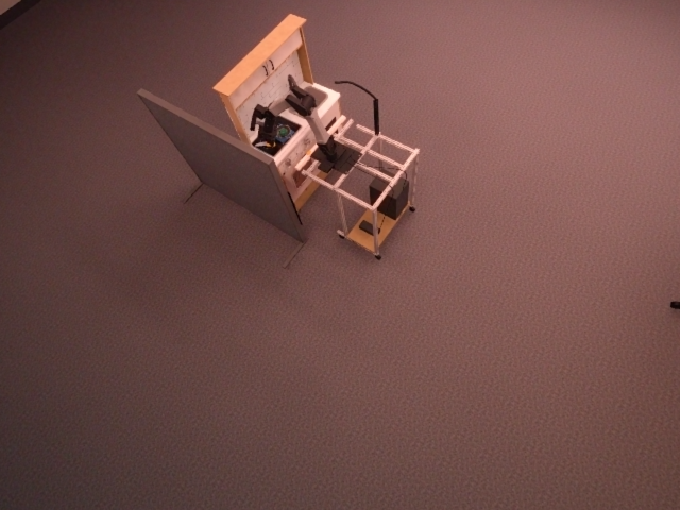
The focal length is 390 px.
[INFO] farther object (the surface at (140, 141) | the surface at (312, 228)): The surface at (140, 141).
[INFO] the surface at (97, 219) distance from viewpoint: 3.0 metres.
[INFO] straight-line distance the surface at (218, 367) to the surface at (491, 176): 2.3 metres.
[INFO] sensor-to-surface at (491, 176) distance: 2.8 metres.
[INFO] depth of the surface at (218, 367): 2.4 metres.
[INFO] estimated depth of the surface at (175, 150): 3.3 metres.
